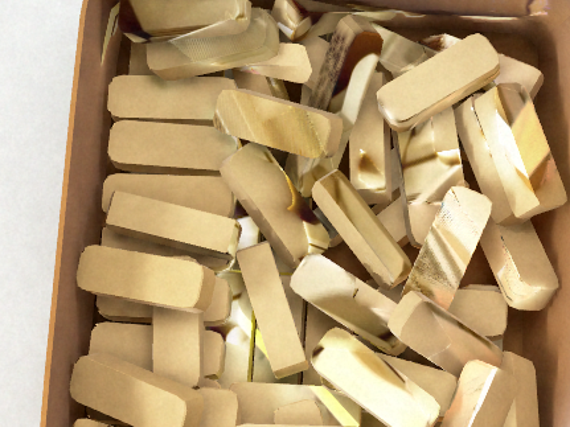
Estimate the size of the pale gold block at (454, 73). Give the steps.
Physical size ≈ 11.3 cm
Edge pixels: (382, 116), (494, 50)
Size in the image = √((494 - 382)² + (116 - 50)²) = 130 px
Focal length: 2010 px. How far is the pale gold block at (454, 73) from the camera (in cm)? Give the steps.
Distance = focal length · physical size / size in the image = 2010 · 11.3 / 130 = 174.7 cm
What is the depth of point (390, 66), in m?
1.778
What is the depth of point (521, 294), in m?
1.713
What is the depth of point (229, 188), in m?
1.766
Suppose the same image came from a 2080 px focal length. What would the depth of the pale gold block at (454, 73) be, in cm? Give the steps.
Distance = focal length · physical size / size in the image = 2080 · 11.3 / 130 = 180.8 cm
